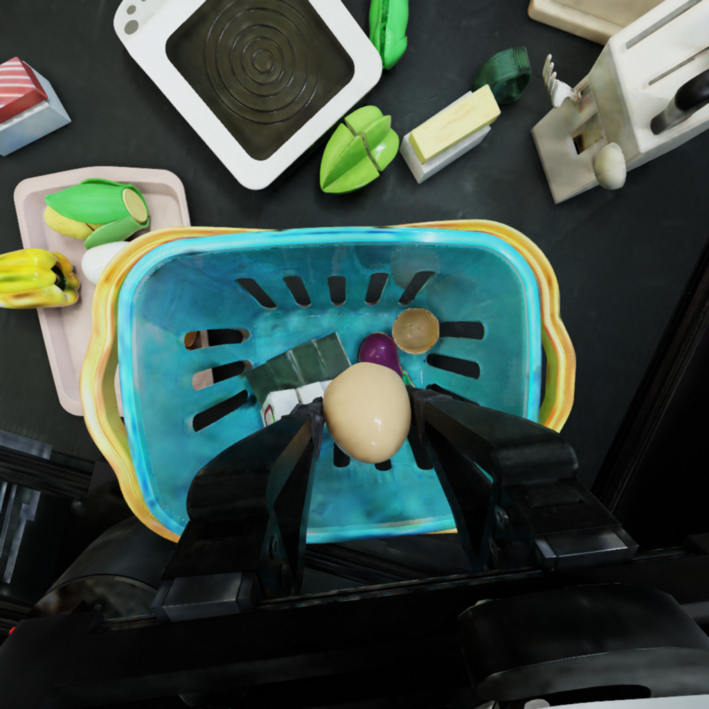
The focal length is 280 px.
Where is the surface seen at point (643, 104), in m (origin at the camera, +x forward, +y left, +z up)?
(0.175, -0.178, 0.154)

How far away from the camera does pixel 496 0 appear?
0.851ft

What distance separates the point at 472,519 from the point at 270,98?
316mm

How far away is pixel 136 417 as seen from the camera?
0.529 ft

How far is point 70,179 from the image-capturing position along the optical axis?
0.824 ft

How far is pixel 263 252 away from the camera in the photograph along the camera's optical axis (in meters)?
0.158

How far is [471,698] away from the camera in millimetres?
62

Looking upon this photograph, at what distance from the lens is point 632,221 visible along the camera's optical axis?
11.41 inches

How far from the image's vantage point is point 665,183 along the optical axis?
11.27 inches

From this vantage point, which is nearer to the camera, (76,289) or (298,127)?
(298,127)

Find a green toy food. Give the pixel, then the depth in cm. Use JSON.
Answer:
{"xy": [345, 176], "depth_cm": 24.7}

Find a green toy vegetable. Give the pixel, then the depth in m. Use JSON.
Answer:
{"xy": [397, 31], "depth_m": 0.237}

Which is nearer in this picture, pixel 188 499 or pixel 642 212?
pixel 188 499

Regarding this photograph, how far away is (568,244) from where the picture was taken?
29.0 cm

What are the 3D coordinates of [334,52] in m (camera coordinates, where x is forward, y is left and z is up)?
(0.229, 0.016, 0.243)

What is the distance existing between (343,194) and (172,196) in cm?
15.9

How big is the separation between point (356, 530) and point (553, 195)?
0.344 m

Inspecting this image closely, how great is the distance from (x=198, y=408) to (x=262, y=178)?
0.193 meters

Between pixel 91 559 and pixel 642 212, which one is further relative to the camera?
pixel 642 212
